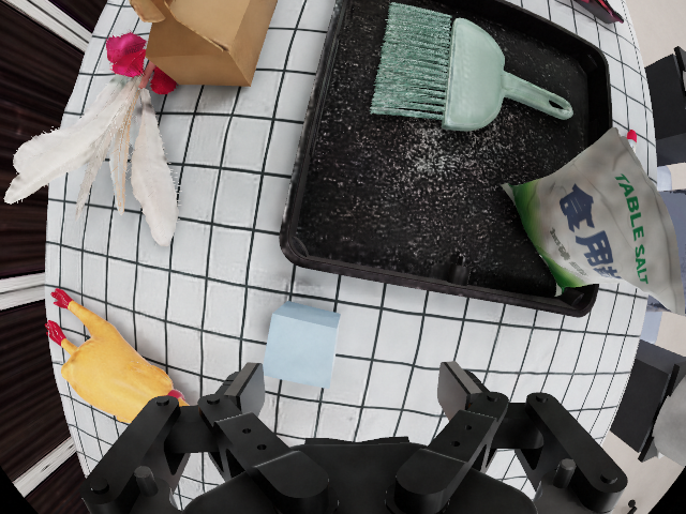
Q: Distance of the light blue cube @ <308, 327> from the lens?
A: Approx. 8.6 inches.
Q: Tell me the distance from the viewpoint to the orange rubber chicken @ <130, 378>.
A: Approx. 8.9 inches.
Q: how far away is the white bag @ <606, 220> from the camera in this shot
A: Approx. 5.7 inches.
Q: Find the depth of the green hand brush @ <471, 92>.
A: Approx. 9.3 inches.
Q: Does the white feather shuttlecock @ <114, 123> appear closer to the camera than pixel <675, 191> in this picture? Write 1 for yes and 0 for no.
A: 1
Q: distance from camera to pixel <258, 368>?
A: Approx. 5.5 inches.
